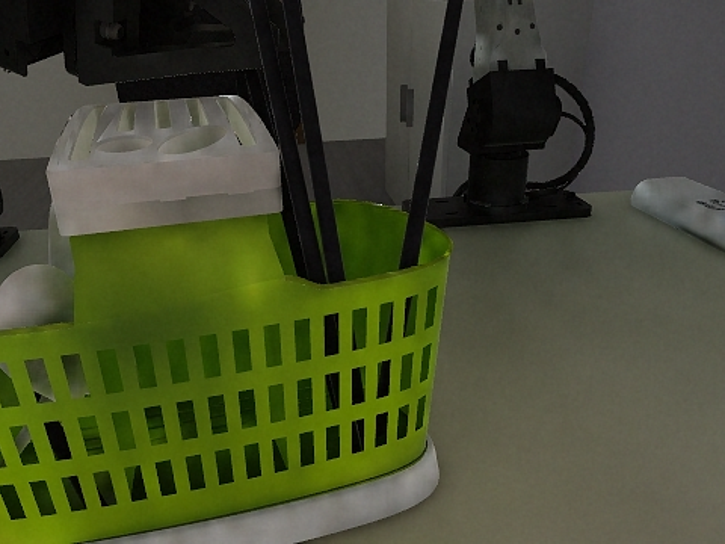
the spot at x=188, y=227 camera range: 0.22 m
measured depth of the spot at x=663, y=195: 0.69 m
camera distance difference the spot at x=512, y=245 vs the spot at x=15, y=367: 0.41 m
